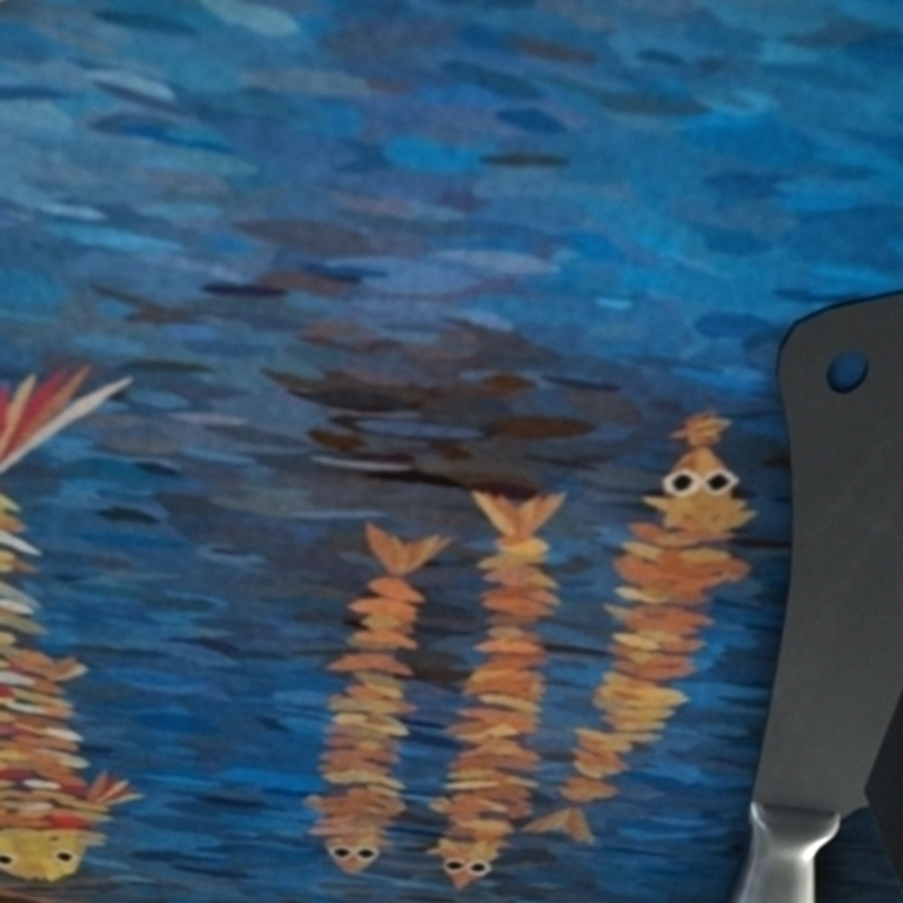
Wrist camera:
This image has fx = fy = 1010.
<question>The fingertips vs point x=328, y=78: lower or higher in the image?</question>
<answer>lower</answer>
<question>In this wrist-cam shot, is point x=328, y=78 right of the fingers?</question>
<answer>no</answer>
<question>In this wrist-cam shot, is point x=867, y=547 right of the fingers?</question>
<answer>yes</answer>
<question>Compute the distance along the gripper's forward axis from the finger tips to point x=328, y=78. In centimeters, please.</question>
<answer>~10 centimeters</answer>
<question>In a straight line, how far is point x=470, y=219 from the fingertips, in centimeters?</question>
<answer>~10 centimeters</answer>
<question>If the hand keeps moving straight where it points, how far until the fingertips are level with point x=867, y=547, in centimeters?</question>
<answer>~10 centimeters</answer>
